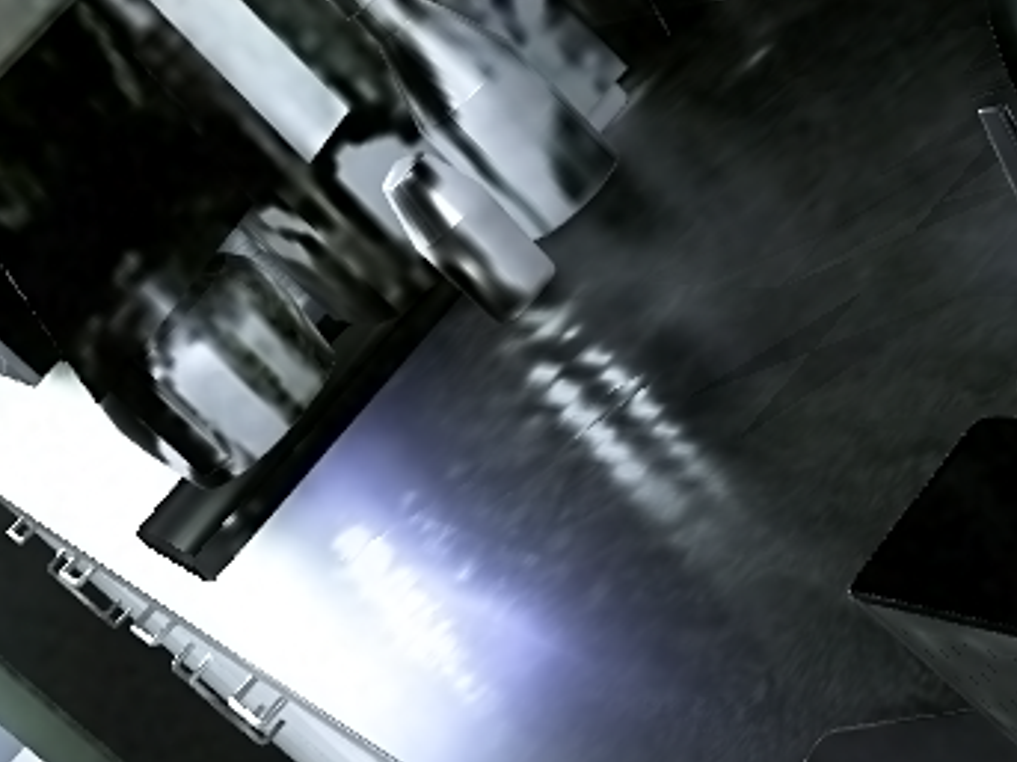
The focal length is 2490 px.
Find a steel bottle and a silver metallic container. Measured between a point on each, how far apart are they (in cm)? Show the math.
Steel bottle: pixel (550, 170), depth ≈ 168.9 cm
Silver metallic container: pixel (502, 256), depth ≈ 160.5 cm
Gap in the image plane ≈ 6.8 cm
Depth gap = 168.9 - 160.5 = 8.4 cm
Straight-line distance = √(gap in the image plane² + depth gap²) = √(6.8² + 8.4²) = 10.8 cm
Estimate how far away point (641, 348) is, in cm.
140.1
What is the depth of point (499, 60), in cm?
167.5
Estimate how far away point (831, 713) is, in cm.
93.9
